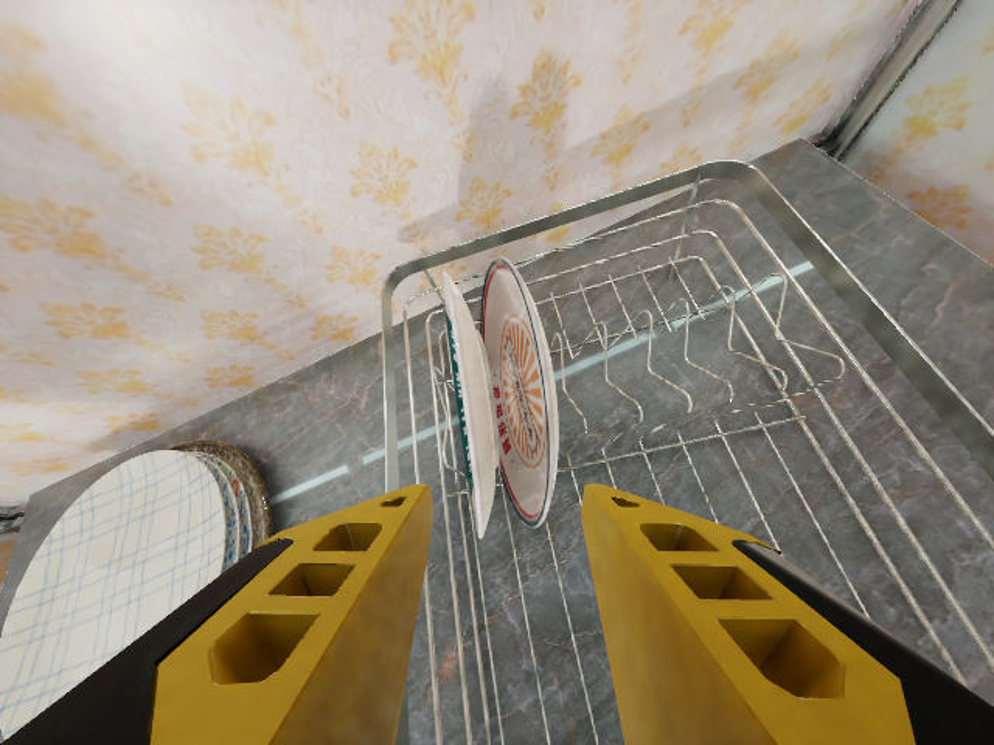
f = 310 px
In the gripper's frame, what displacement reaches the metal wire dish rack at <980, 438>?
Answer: 0.227 meters right, then 0.019 meters down, then 0.056 meters forward.
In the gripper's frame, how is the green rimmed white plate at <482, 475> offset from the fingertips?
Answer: 0.010 meters left, then 0.036 meters down, then 0.047 meters forward.
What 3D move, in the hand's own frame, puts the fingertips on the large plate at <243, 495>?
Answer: 0.267 meters left, then 0.182 meters down, then 0.168 meters forward.
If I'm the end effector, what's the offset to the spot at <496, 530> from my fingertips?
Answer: 0.004 meters left, then 0.177 meters down, then 0.127 meters forward.
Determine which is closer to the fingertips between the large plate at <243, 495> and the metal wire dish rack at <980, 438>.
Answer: The metal wire dish rack.
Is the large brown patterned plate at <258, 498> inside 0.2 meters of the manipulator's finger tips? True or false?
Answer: False.
